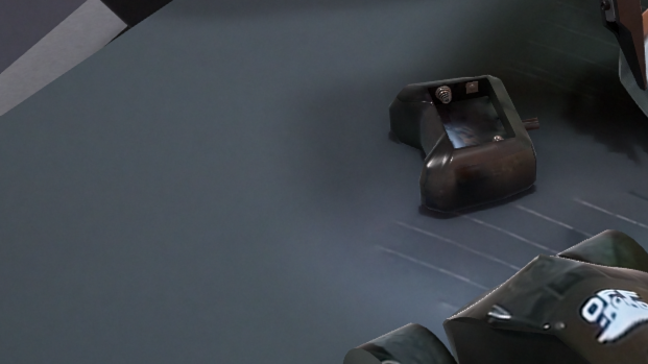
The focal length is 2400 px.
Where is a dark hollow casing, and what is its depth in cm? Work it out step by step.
Pixel: (444, 125)
Opposite edges: (421, 150), (538, 121)
Span in pixels = sqrt((538 - 421)^2 + (150 - 121)^2) = 121 px
True span ≈ 6.0 cm
Depth = focal length * true span / span in pixels = 2400 * 6.0 / 121 = 119.0 cm
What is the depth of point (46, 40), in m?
1.731
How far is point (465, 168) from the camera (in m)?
1.156
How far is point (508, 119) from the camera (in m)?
1.182
